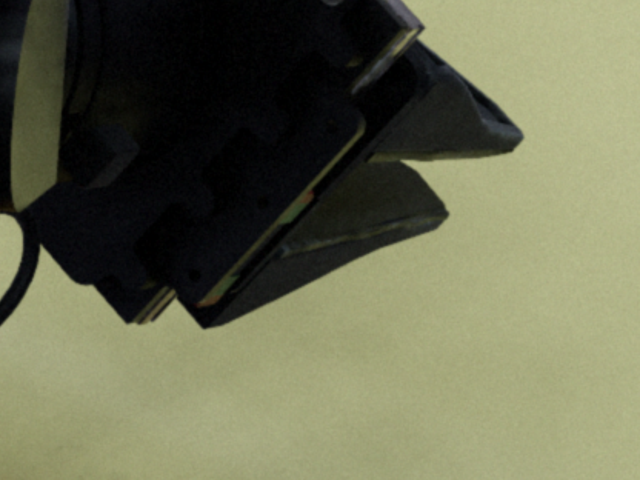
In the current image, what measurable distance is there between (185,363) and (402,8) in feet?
0.589

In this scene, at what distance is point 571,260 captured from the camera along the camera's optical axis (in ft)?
3.000

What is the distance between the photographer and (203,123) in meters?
0.745

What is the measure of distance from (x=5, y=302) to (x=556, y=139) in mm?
229

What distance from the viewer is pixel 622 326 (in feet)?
2.962

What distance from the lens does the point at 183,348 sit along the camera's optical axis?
90.2 centimetres

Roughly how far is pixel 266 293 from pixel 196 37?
0.236ft

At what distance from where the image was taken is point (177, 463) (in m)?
0.895

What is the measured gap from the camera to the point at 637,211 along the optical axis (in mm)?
923

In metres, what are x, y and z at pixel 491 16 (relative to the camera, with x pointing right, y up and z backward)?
(0.040, 0.053, -0.960)

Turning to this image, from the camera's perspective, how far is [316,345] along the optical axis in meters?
0.900

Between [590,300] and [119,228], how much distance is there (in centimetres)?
18.2

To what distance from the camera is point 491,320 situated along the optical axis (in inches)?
35.58

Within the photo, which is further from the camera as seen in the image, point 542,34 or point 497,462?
point 542,34

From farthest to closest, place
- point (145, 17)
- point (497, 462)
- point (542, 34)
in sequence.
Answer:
point (542, 34) > point (497, 462) > point (145, 17)

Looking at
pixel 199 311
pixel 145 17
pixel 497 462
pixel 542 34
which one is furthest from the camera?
pixel 542 34

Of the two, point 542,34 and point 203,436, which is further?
point 542,34

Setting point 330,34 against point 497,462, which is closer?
point 330,34

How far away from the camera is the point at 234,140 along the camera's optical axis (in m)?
0.746

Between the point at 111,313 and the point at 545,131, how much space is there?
0.110m

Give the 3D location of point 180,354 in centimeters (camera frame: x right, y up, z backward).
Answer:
(-3.1, -2.5, -90.1)

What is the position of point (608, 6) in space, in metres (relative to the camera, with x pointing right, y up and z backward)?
(0.068, 0.055, -0.961)

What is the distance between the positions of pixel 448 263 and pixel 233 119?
0.587 feet
